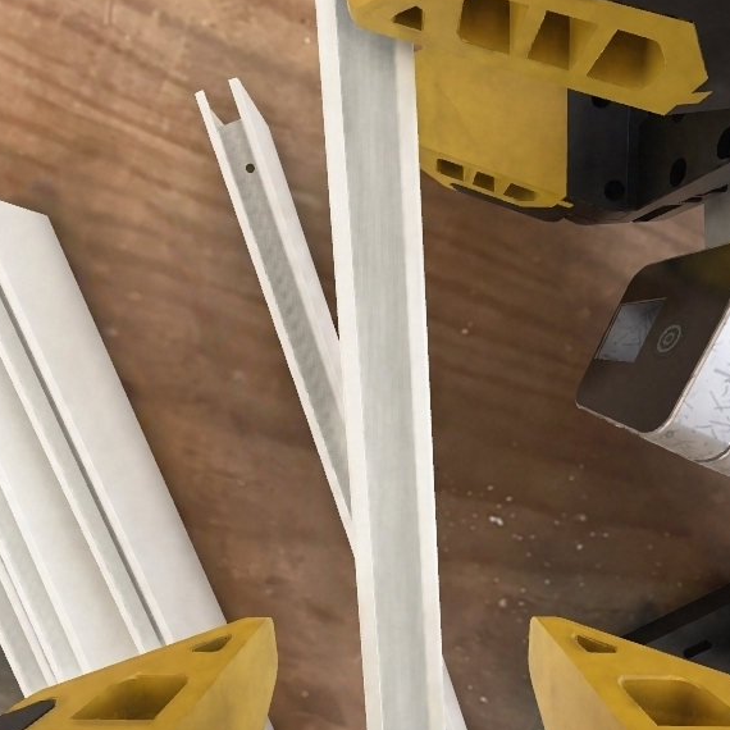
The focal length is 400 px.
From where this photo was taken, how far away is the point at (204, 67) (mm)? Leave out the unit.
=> 204
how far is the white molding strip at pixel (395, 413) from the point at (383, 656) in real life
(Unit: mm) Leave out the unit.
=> 65
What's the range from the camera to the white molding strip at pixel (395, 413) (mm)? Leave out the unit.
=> 97
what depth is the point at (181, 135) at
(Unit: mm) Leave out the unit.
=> 208
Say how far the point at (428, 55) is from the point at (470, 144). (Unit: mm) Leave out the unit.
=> 27
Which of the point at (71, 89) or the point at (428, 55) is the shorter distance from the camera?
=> point at (428, 55)
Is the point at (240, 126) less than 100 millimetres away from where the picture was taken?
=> no
